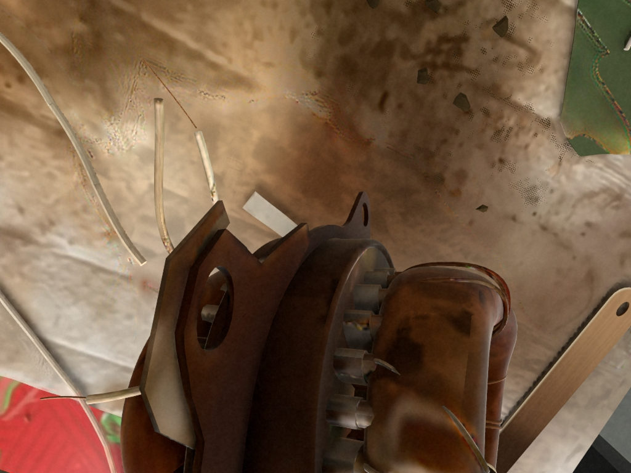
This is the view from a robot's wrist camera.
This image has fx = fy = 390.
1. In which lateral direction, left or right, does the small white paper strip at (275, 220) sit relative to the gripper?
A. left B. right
A. left
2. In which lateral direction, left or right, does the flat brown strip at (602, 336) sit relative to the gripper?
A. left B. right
B. right
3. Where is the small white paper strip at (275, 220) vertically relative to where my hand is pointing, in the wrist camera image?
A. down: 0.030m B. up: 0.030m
B. up: 0.030m
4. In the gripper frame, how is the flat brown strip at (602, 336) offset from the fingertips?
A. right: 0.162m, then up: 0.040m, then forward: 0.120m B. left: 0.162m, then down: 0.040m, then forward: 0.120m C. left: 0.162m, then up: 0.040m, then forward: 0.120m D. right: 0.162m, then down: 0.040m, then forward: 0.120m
D. right: 0.162m, then down: 0.040m, then forward: 0.120m
